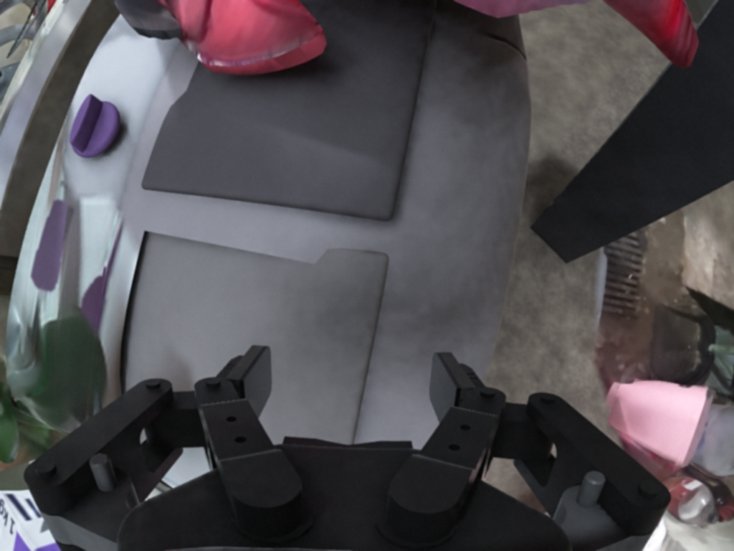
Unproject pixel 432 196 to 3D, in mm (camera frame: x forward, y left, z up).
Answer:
(208, -38, 45)

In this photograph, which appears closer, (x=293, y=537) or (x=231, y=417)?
(x=293, y=537)

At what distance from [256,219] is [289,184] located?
0.032m

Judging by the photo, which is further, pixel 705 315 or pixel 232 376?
pixel 705 315

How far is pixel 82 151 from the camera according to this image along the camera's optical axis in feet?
0.699

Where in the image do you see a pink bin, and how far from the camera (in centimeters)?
[660, 428], 65.5 centimeters

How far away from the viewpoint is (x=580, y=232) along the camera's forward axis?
69.9 centimetres

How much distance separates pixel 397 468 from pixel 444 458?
0.012 metres

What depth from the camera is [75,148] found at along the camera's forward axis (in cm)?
21.5

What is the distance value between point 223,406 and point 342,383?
0.127 m

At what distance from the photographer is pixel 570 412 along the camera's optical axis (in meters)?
0.090

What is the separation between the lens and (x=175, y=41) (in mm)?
248

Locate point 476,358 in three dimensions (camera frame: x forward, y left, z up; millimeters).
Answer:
(206, -63, -48)

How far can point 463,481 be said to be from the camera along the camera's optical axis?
0.182 feet

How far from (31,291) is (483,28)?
1.301 feet

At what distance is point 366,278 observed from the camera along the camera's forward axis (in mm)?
208

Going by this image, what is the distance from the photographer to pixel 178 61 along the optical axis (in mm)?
246
